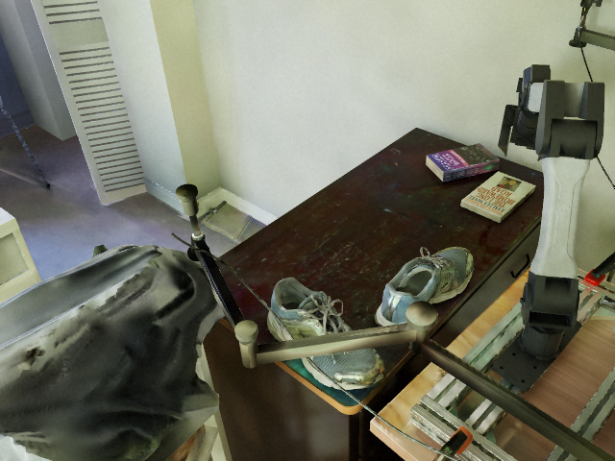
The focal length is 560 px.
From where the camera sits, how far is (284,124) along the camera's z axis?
7.202ft

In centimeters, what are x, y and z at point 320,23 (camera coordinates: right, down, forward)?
(4.2, -67.5, 182.3)

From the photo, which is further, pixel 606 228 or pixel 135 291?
pixel 606 228

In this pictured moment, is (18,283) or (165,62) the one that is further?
(165,62)

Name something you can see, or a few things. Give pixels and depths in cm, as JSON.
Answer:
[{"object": "grey shoe", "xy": [452, 274], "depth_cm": 110.9}, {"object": "purple paperback book", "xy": [449, 160], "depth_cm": 150.2}]

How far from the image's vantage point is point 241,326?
69.6cm

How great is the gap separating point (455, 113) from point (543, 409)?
3.111 feet

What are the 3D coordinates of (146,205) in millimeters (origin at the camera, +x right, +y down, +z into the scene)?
(-806, -127, 2801)

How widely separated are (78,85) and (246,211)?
3.060 ft

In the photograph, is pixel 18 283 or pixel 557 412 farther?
pixel 18 283

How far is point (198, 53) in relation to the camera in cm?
233.5

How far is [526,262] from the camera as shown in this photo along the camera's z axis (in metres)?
1.443

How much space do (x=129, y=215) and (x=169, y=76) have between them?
0.786m

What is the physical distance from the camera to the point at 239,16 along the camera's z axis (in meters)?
2.072

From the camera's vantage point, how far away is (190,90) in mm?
2382

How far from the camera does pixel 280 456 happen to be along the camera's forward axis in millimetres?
1322

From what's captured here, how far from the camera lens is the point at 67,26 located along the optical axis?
7.645 ft

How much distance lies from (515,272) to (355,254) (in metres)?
0.440
